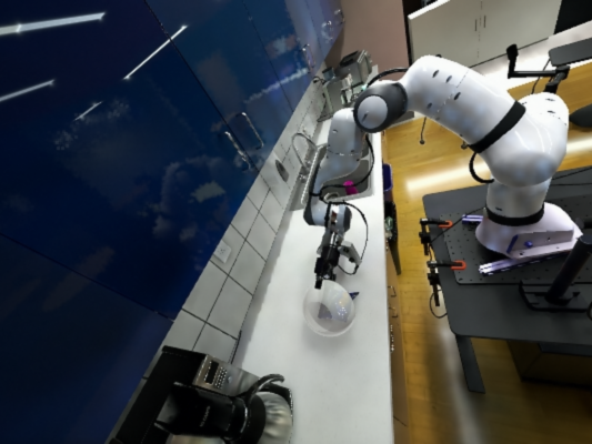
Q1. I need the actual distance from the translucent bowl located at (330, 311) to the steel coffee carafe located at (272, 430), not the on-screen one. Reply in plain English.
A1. Looks like 0.345 metres.

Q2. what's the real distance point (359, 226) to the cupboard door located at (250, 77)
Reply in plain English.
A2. They're about 0.784 metres apart.

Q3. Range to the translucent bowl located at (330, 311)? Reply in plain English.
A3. The depth is 0.707 metres.

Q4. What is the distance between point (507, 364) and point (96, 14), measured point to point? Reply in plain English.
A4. Somewhere around 1.965 metres.

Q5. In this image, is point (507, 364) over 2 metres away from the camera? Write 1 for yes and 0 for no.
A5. 0

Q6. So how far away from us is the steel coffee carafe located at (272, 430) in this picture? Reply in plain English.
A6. The depth is 0.594 metres.

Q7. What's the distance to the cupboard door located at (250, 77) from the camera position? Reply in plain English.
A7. 0.686 metres.

